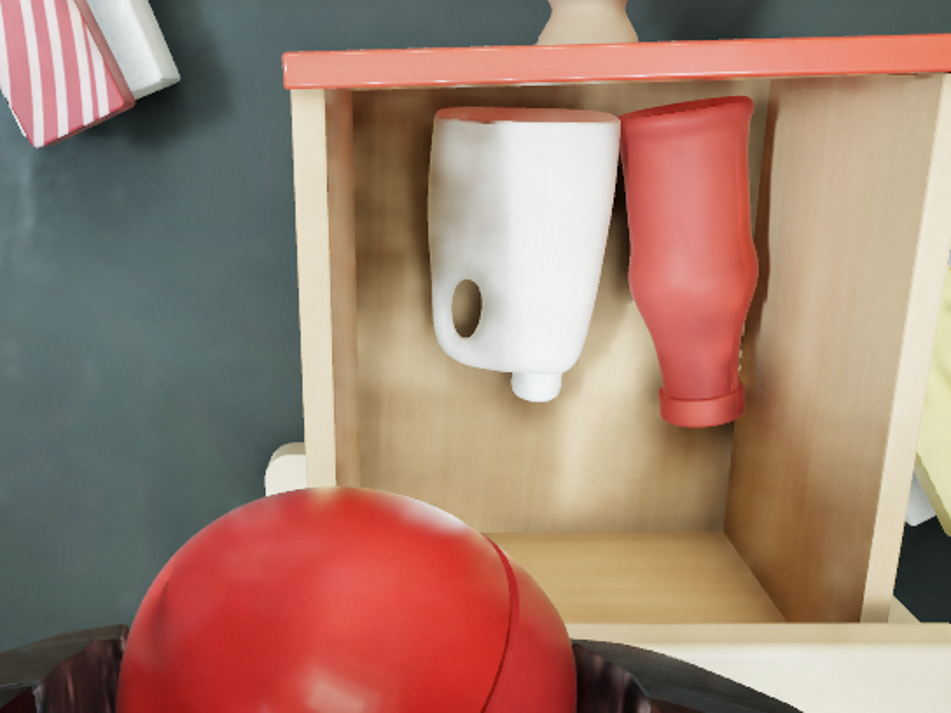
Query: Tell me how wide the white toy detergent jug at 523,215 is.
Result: About 3.9 cm
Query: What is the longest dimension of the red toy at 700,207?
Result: About 7.5 cm
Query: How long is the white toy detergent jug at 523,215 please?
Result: About 6.0 cm
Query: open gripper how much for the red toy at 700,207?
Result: About 2.8 cm
